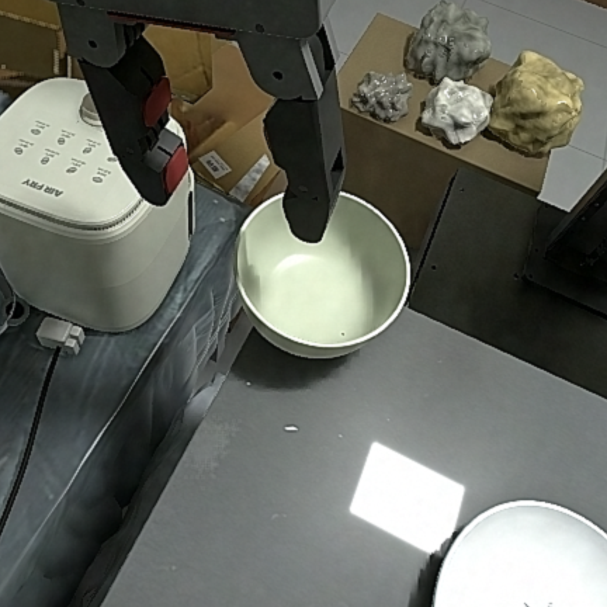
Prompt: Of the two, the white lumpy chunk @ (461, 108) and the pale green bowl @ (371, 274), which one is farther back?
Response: the white lumpy chunk

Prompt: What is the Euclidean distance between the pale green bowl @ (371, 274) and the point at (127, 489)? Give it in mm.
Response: 560 mm

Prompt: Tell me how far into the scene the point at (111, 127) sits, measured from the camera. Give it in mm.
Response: 402 mm

